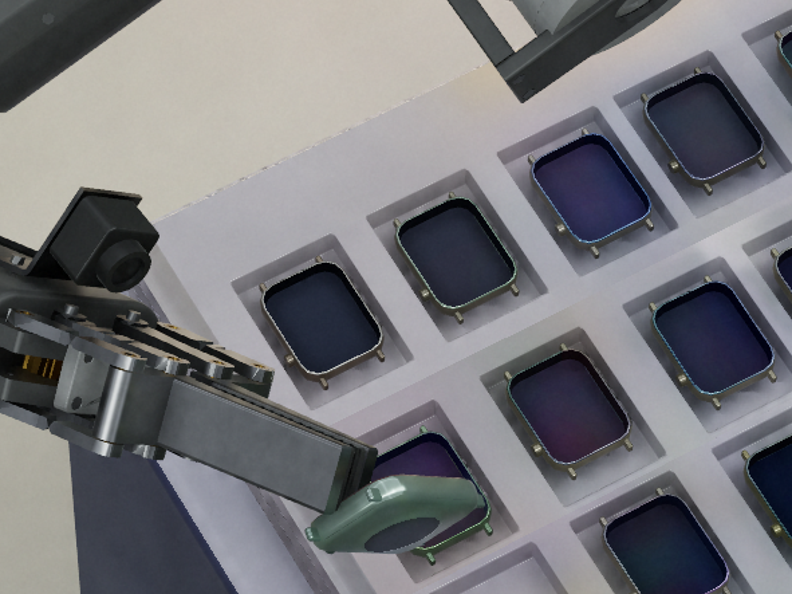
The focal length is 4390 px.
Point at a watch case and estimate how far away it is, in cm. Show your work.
Pixel: (405, 499)
Opposite edges: (332, 553), (454, 477)
Span in the image = √((454 − 332)² + (553 − 477)²) = 144 px
Actual span ≈ 4.3 cm
Depth = focal length × actual span ÷ span in the image = 4390 × 4.3 ÷ 144 = 131.1 cm
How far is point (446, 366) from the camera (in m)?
1.758
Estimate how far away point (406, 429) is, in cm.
175.4
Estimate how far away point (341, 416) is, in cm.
174.7
